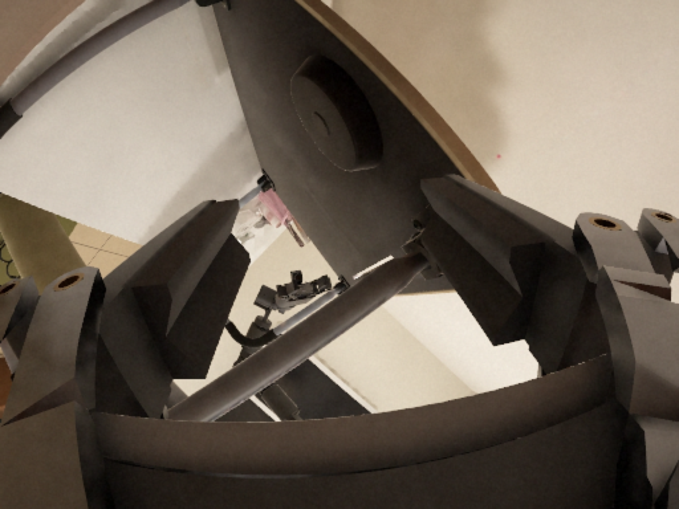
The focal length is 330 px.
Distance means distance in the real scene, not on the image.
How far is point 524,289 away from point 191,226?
2.96 inches

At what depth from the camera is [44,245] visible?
49.6cm

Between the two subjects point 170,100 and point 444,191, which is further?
point 170,100

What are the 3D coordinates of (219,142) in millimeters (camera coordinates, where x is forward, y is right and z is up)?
(469, -188, 175)

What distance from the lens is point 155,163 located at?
376mm

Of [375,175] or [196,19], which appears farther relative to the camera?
[196,19]

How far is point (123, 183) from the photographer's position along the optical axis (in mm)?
347

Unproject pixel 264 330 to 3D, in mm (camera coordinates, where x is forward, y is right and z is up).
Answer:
(1004, -238, -242)

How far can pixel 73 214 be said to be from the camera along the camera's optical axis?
0.975 ft

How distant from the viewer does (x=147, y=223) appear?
46.2 centimetres

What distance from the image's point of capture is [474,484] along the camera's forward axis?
0.053ft

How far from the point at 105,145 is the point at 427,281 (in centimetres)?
34.9

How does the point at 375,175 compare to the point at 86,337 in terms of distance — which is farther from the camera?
the point at 375,175

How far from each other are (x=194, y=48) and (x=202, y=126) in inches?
5.39

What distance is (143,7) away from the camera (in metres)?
0.165

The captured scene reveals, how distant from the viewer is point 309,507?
0.016m

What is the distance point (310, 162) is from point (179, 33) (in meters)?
0.194
